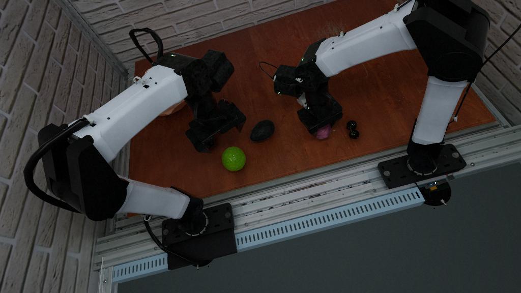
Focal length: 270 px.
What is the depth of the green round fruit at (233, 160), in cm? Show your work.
Actual span ≈ 7.0 cm
Edges: (233, 146), (233, 170)
Apparent span = 170 - 146 = 24 px
Distance from the camera = focal length × actual span / apparent span = 270 × 7.0 / 24 = 78.8 cm
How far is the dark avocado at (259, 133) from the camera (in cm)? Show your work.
Actual span ≈ 8.7 cm
Edges: (252, 141), (272, 121)
Apparent span = √((272 - 252)² + (141 - 121)²) = 28 px
Distance from the camera = focal length × actual span / apparent span = 270 × 8.7 / 28 = 83.9 cm
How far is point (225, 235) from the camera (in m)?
0.706
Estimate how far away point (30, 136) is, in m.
0.659
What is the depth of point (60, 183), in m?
0.383
